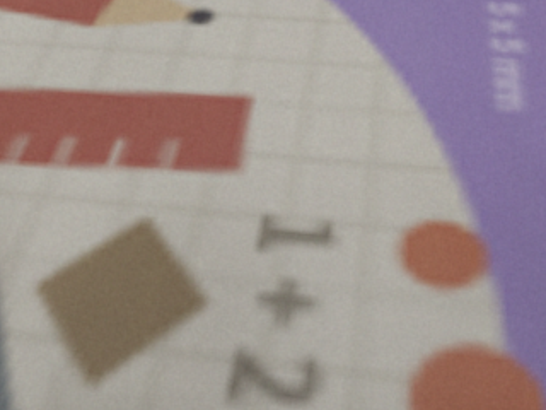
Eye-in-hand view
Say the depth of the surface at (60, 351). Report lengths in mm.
around 104 mm

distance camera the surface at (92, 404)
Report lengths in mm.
around 99 mm

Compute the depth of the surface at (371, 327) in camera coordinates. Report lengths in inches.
around 4.2 in

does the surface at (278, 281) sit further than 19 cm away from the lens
no

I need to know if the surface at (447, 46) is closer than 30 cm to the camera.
yes

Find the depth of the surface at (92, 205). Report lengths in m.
around 0.121 m

